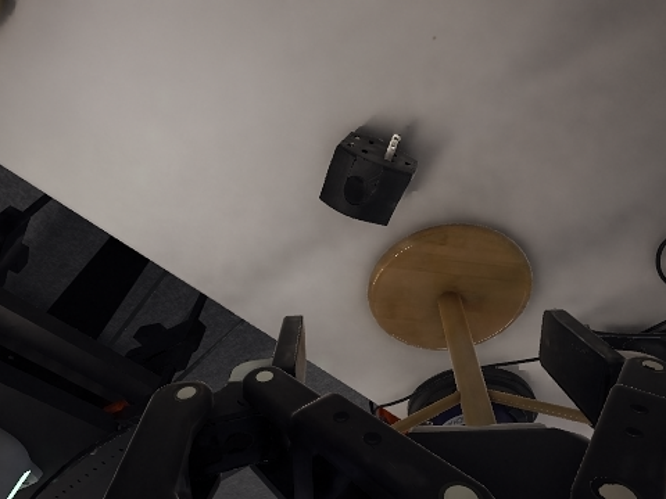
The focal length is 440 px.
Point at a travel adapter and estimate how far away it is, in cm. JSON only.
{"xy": [372, 172], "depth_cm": 32.6}
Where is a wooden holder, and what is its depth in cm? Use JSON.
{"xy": [458, 308], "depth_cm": 42.2}
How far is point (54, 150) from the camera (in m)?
0.38
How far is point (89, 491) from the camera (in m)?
0.69
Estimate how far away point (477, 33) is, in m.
0.32
